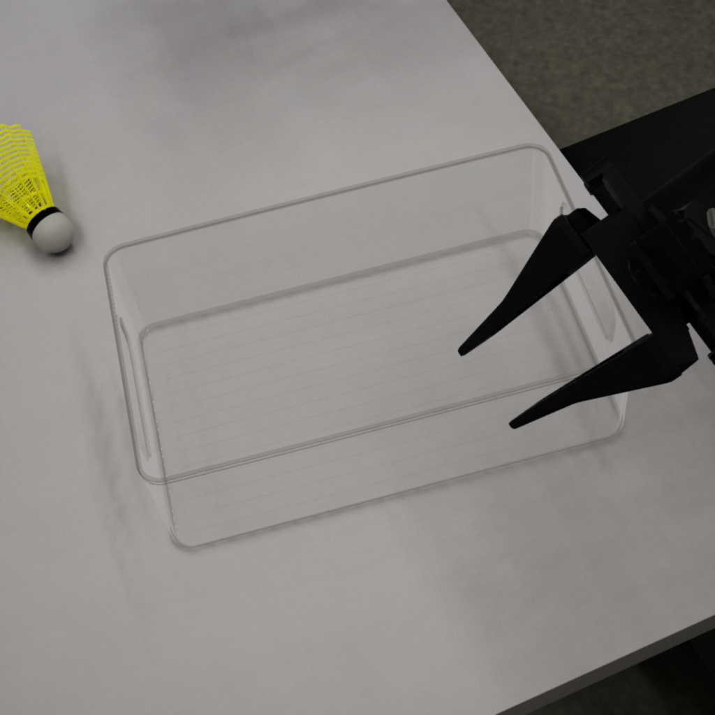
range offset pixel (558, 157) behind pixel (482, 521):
14 centimeters
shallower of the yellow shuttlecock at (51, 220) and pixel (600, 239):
pixel (600, 239)
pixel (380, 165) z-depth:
83 centimeters
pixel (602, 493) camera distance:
68 centimeters
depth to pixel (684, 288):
47 centimeters
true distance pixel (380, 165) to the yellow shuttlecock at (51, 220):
21 centimeters
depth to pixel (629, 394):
71 centimeters
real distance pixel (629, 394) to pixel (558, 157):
18 centimeters
